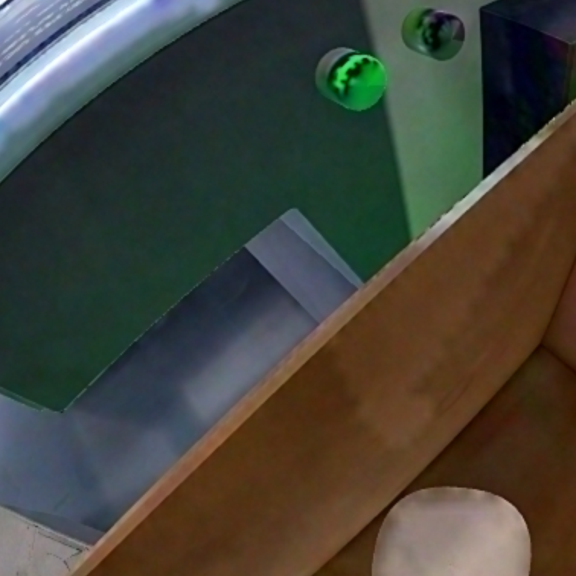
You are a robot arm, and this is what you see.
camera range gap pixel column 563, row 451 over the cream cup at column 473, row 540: 14.1 cm
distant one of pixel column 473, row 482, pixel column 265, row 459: pixel column 473, row 482
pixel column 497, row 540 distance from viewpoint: 19.1 cm
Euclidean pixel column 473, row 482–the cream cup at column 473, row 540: 17.6 cm
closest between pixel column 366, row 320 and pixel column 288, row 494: pixel column 366, row 320
